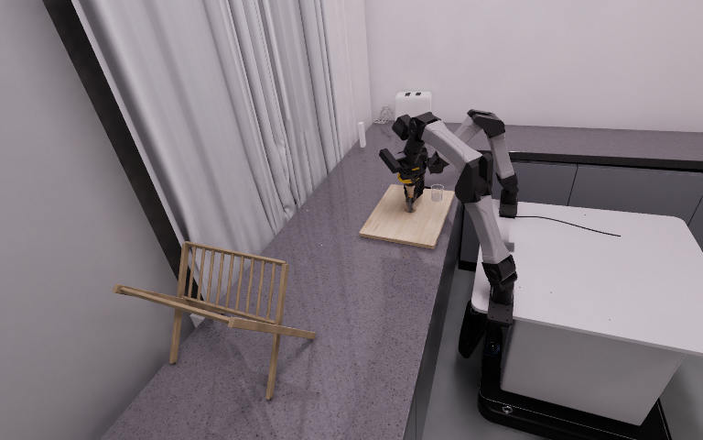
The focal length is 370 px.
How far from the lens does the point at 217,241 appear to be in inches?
44.31

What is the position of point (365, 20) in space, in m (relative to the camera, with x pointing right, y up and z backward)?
(0.080, 1.129, -2.100)

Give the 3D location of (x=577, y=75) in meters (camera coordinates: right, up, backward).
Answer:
(1.137, 0.726, -1.865)

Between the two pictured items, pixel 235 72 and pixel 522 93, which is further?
pixel 522 93

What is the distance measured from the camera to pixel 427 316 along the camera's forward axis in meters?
1.021

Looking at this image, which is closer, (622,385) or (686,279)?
(686,279)

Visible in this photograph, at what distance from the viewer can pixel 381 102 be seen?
2329 mm

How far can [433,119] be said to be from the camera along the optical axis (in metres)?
1.125

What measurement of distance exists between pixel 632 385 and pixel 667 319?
1.221ft

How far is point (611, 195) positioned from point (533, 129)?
51.7 cm

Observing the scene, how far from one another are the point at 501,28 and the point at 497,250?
136.8 cm

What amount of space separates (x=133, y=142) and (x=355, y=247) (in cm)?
75.5

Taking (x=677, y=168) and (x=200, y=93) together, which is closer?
(x=200, y=93)

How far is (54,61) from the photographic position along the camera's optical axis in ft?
2.500

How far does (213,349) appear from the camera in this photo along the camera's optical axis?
0.998 meters

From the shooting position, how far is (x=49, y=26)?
0.746 m

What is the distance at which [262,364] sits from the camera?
94.5 centimetres

